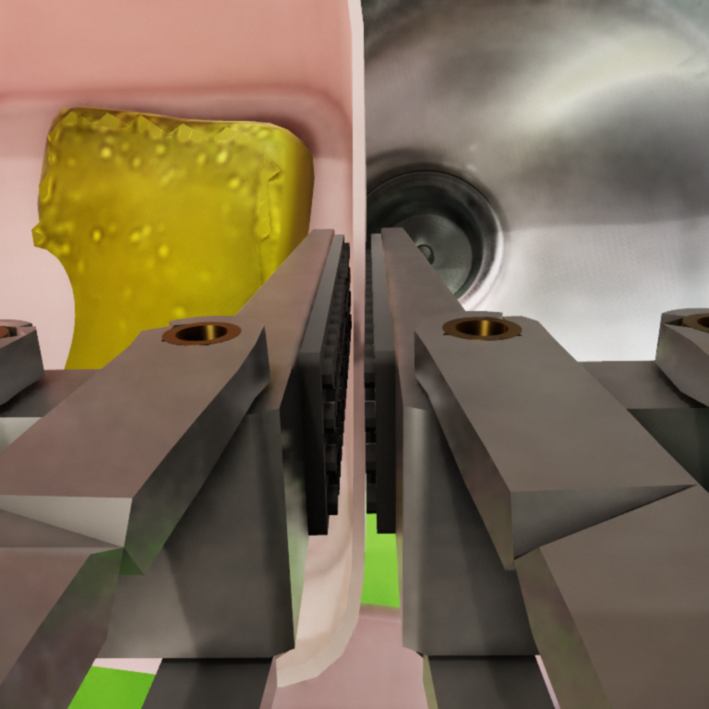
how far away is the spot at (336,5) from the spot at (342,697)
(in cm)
18.6

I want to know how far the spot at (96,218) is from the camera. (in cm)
17.2

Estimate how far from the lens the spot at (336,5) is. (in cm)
13.2

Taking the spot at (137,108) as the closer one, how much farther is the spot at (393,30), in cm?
22.3

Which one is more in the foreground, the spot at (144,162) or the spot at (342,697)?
spot at (144,162)

